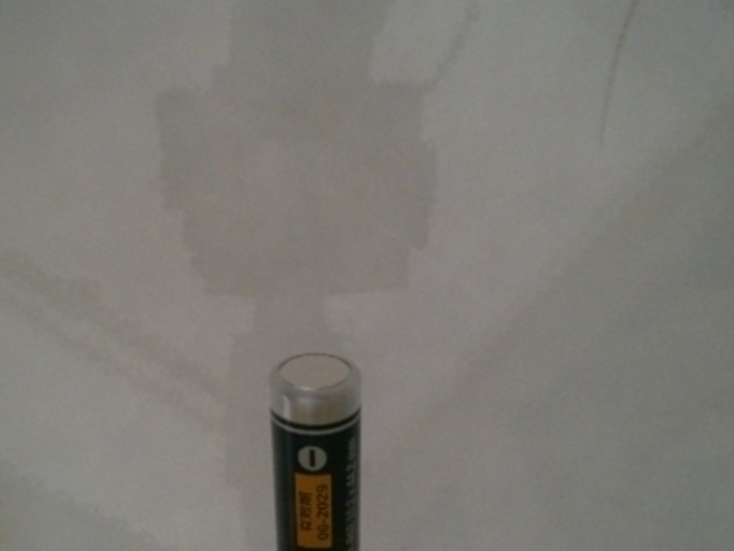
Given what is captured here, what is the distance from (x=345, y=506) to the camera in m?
0.077

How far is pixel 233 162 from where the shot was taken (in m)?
0.121

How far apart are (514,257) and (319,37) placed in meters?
0.052

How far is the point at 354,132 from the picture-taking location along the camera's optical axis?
121mm

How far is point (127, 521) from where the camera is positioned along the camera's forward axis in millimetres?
149

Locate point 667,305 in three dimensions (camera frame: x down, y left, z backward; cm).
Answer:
(0.6, -5.7, -13.9)

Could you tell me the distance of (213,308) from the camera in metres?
0.131

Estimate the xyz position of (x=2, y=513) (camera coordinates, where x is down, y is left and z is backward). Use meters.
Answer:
(0.052, 0.079, -0.145)

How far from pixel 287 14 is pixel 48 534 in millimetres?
119

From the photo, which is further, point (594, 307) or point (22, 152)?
point (594, 307)

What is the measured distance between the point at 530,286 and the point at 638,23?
47 millimetres

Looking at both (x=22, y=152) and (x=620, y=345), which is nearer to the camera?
(x=22, y=152)

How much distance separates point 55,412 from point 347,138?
8.0 centimetres

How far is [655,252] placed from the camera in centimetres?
13.5

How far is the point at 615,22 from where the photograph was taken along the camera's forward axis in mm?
118

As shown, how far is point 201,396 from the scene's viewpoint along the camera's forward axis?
0.138 meters

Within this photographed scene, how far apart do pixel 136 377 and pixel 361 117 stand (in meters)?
0.066

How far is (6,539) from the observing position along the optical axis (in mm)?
148

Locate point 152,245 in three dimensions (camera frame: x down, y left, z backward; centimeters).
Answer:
(-0.5, 3.9, -12.5)

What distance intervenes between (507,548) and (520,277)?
0.219ft
